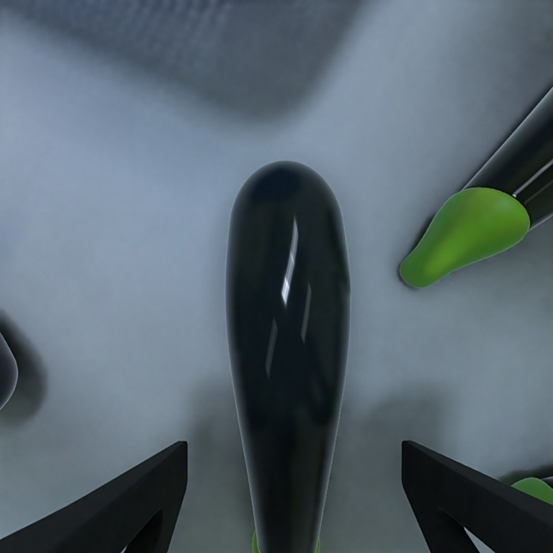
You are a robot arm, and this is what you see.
Input: Does reaching the spot at (178,154) mean moving the hand left or right? Tell me briefly.
Output: Left, judging by the image.
Input: Does reaching the spot at (88,234) mean moving the hand left or right? Tell me briefly.
Output: Left, judging by the image.
Input: Does reaching the spot at (224,328) mean moving the hand left or right? Tell me briefly.
Output: Left, judging by the image.
Input: In the eye-in-hand camera, how far vertically is the spot at (224,328) from the gripper's approach line? Tell me briefly.
Output: Approximately 31 millimetres up.
Input: What vertical correction in the tool frame aligns the tool tip with the spot at (88,234)? Answer in a sentence.
Output: Moving 78 millimetres up aligns it.
Input: Vertical misalignment, gripper frame, to the spot at (178,154): how much and which way? Tell me briefly.
Output: Roughly 117 millimetres up.
